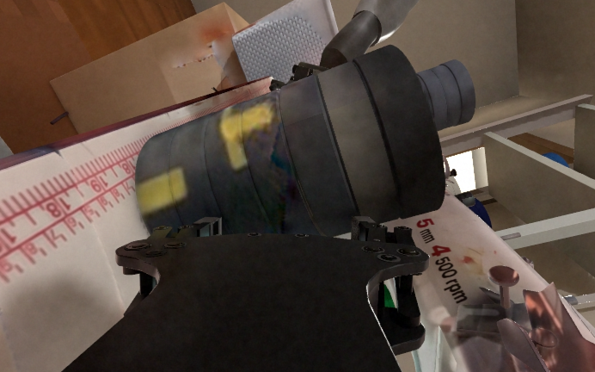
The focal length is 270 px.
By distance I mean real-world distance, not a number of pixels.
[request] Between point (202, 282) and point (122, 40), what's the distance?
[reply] 178.7cm.
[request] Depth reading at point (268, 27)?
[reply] 75.7cm.
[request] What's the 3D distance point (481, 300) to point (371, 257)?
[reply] 12.2cm.
